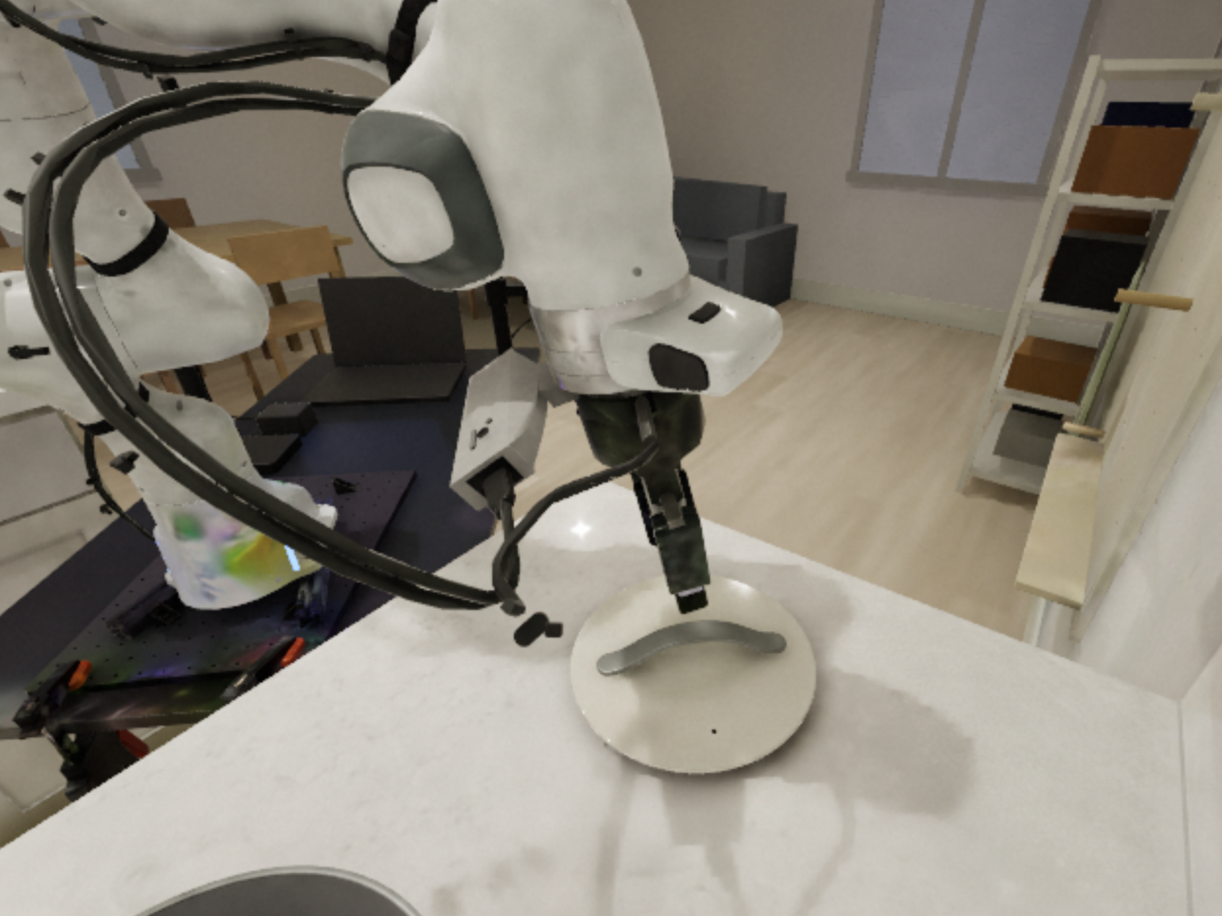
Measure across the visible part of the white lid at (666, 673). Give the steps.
True span ≈ 19.8 cm
Endpoints: (570, 673), (815, 673)
Apparent span = 815 - 570 = 245 px
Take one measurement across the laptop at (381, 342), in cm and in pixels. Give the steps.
True span ≈ 32.2 cm
Endpoints: (330, 342), (464, 342)
Apparent span = 464 - 330 = 134 px
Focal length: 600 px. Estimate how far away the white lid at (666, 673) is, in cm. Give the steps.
Distance from the camera = focal length · true span / apparent span = 600 · 19.8 / 245 = 48.5 cm
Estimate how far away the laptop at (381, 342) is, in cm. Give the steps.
Distance from the camera = focal length · true span / apparent span = 600 · 32.2 / 134 = 144.2 cm
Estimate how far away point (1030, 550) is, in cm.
116.8
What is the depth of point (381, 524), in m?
0.929
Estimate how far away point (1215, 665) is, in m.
0.450
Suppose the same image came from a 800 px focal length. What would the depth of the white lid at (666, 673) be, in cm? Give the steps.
Distance from the camera = focal length · true span / apparent span = 800 · 19.8 / 245 = 64.7 cm
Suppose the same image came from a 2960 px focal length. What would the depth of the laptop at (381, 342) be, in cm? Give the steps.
Distance from the camera = focal length · true span / apparent span = 2960 · 32.2 / 134 = 711.3 cm
